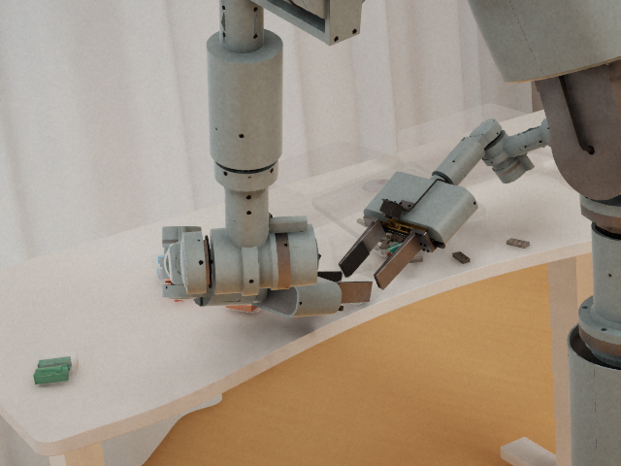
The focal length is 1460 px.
**How much farther from the camera is the surface at (400, 179) than the surface at (606, 177), in m?**
Along the optical axis, the surface at (400, 179) is offset behind the surface at (606, 177) by 0.70 metres.

**Find which of the surface at (606, 308) and the surface at (381, 277) lies farther from the camera.**
Between the surface at (606, 308) and the surface at (381, 277), the greater distance from the camera belongs to the surface at (381, 277).

**Work out whether the surface at (31, 429) or the clear container at pixel (331, 248) is the more distant one.**
In this photo, of the surface at (31, 429) and the clear container at pixel (331, 248), the more distant one is the clear container at pixel (331, 248).

**i need the depth for the surface at (311, 245)
Use m.**
The surface at (311, 245) has a depth from the camera of 1.52 metres.

**Checking: how far is the surface at (431, 250) from my camera right now, in m?**
Relative to the camera, the surface at (431, 250) sits at a depth of 2.10 metres.

**Tell me the distance between the surface at (431, 250) and the clear container at pixel (331, 248). Use m.**
A straight line from the surface at (431, 250) to the clear container at pixel (331, 248) would be 0.15 metres long.

